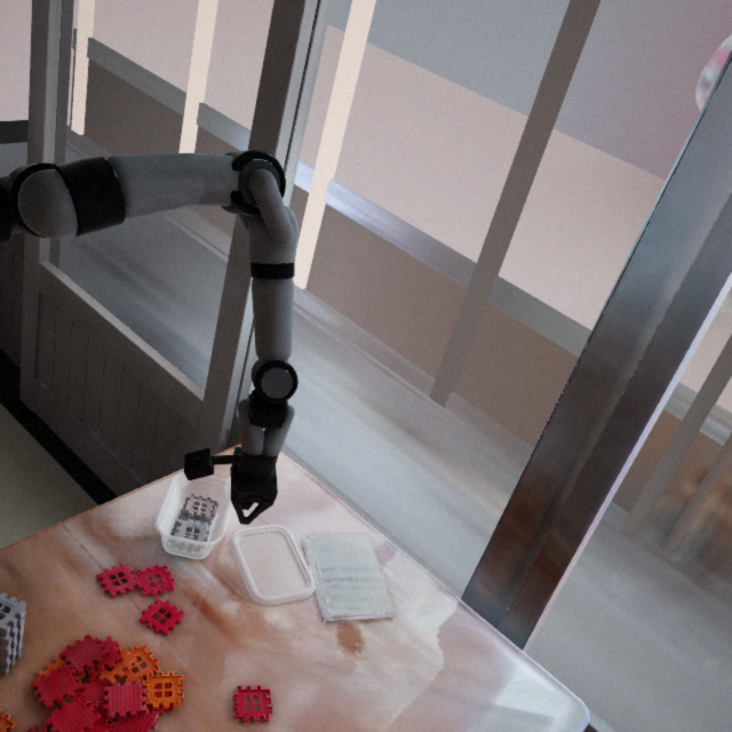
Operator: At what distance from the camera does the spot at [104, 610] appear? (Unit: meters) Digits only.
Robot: 1.23
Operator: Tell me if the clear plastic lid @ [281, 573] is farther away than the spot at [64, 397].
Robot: no
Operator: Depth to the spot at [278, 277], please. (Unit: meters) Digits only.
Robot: 1.17
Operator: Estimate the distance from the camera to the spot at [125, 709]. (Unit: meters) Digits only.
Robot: 1.09
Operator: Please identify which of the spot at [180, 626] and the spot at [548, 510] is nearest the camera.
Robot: spot at [180, 626]
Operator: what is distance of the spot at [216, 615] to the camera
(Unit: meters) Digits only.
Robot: 1.28
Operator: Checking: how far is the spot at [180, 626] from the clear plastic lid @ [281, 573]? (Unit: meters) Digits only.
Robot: 0.20
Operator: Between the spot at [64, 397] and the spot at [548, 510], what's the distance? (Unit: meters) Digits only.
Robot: 1.63
